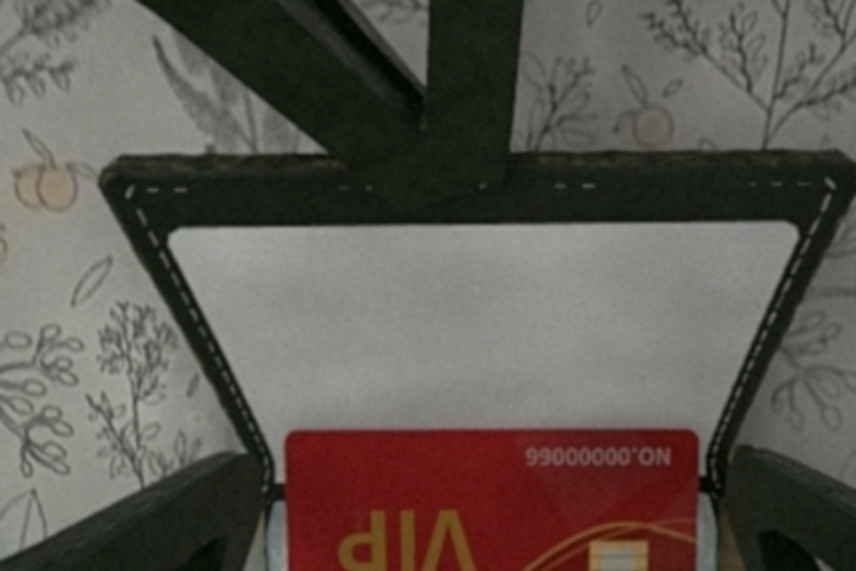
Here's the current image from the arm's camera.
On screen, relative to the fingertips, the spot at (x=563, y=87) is higher.
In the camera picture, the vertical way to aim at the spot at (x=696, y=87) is up.
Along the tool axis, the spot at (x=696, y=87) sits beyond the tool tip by 2 in.
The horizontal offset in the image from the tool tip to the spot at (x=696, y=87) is 2 in right.
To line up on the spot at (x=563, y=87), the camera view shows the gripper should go up.
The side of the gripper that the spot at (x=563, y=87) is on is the right.
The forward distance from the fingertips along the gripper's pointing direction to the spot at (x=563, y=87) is 2 in.
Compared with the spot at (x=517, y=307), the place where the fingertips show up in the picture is lower.
